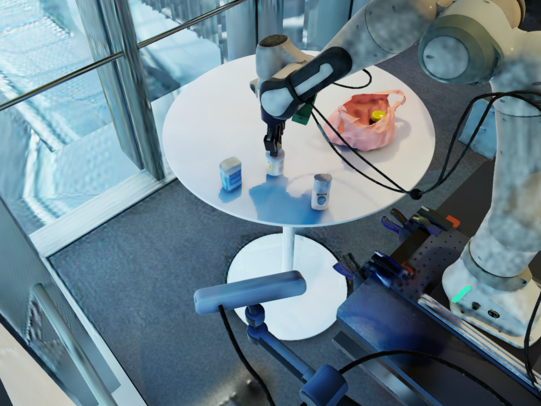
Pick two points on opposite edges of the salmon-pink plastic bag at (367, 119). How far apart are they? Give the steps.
True span ≈ 18.8 cm
Endpoints: (364, 93), (371, 149)
Span in pixels = sqrt((371 - 364)^2 + (149 - 93)^2) = 56 px
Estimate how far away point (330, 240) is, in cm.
245.6
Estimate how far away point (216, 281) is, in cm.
231.8
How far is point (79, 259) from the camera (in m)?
2.46
